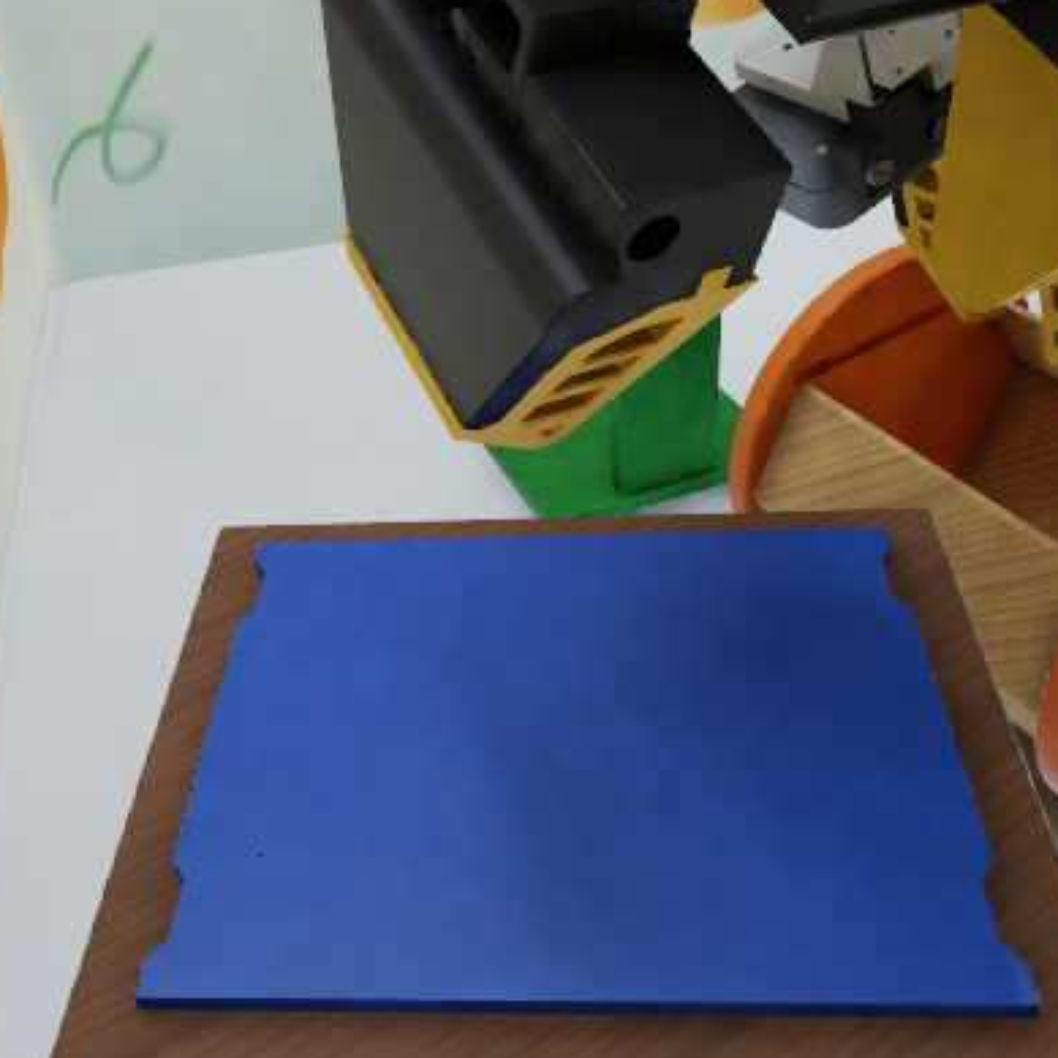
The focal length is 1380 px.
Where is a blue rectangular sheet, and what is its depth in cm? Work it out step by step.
Location: (686, 692)
Edges: (195, 772), (965, 772)
Apparent span = 965 - 195 = 770 px
Actual span ≈ 13.0 cm
Distance from the camera = focal length × actual span / apparent span = 1380 × 13.0 / 770 = 23.3 cm
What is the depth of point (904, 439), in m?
0.49
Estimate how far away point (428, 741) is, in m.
0.24
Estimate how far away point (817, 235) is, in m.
0.75
